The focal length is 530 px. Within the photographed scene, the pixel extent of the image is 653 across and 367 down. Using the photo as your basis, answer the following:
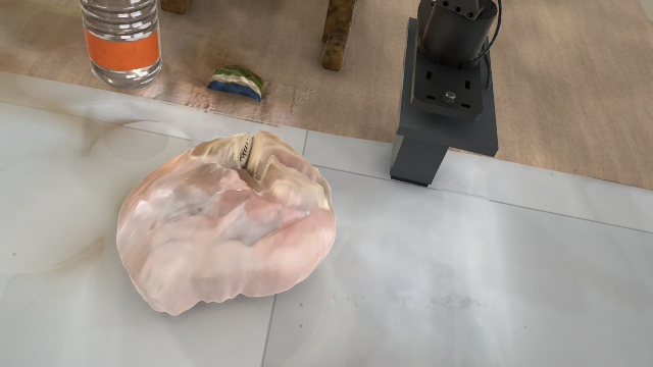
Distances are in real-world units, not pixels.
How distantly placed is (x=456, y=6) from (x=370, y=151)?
0.268m

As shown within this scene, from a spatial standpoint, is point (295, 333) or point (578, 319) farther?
point (578, 319)

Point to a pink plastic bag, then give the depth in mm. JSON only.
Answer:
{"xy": [196, 251], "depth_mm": 459}

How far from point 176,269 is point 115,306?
12.3cm

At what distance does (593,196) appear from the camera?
0.750 m

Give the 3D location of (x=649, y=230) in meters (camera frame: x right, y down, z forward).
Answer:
(0.438, 0.064, 0.724)

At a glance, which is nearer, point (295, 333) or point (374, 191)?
point (295, 333)

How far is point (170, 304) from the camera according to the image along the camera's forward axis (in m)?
0.468

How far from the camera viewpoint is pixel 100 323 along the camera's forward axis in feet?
1.683

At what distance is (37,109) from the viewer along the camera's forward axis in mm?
680

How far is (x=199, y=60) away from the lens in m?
0.794

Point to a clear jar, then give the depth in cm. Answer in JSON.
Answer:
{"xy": [113, 52], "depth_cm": 67.8}

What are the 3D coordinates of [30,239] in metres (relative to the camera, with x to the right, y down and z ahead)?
(-0.311, 0.058, 0.559)

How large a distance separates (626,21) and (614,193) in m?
0.541

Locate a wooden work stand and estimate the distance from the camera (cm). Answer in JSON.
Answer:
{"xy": [340, 31], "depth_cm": 85.5}

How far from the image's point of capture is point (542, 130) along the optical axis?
82.2 centimetres

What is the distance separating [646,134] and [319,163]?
0.552 m

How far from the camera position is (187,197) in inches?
19.57

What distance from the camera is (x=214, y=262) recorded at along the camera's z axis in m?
0.461

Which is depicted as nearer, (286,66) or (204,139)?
(204,139)
